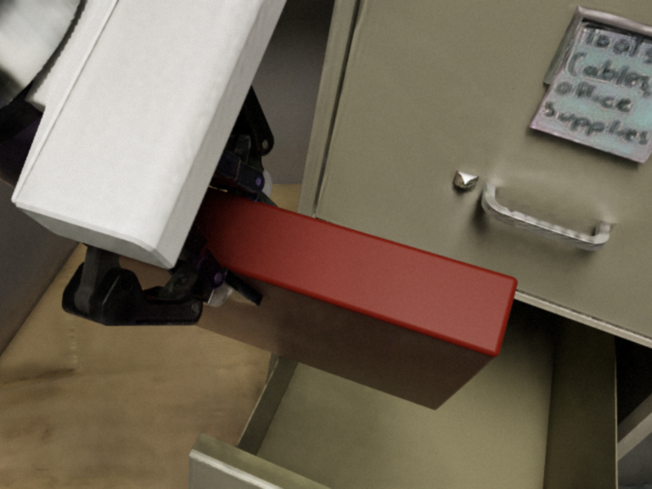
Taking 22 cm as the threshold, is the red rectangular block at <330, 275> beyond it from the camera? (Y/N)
Y
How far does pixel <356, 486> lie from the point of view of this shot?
approx. 69.7 cm
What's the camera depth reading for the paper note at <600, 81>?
approx. 39.4 cm
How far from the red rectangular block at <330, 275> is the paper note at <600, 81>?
approx. 23.1 cm
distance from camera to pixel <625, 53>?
approx. 38.0 cm
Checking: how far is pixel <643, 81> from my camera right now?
approx. 38.6 cm
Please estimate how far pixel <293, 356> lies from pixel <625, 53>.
approx. 33.3 cm
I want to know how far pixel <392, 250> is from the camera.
approx. 29.7 cm
